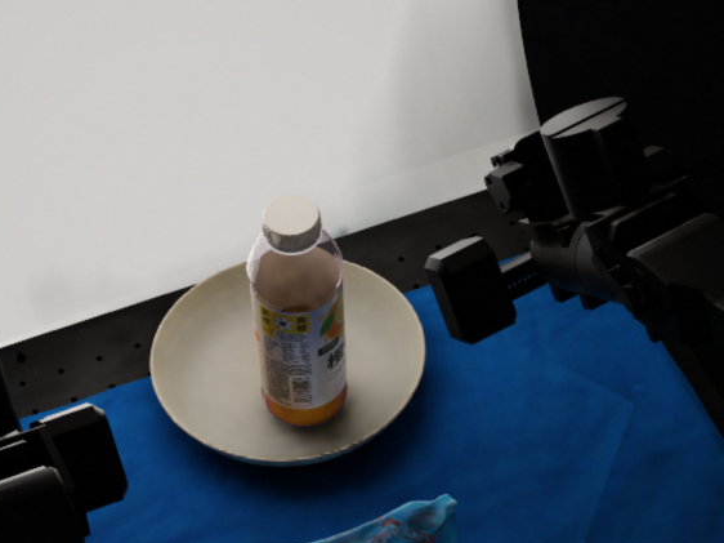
(1) Can the hand, opened 0.2 metres, get around the orange drink bottle seen at <287, 328>?
[A] Yes
[B] No
Solution: [A]
(2) What distance is the orange drink bottle seen at <287, 328> from the camera at?
[A] 0.79 metres
[B] 2.78 metres
[C] 1.83 metres
[D] 1.21 metres
Solution: [B]
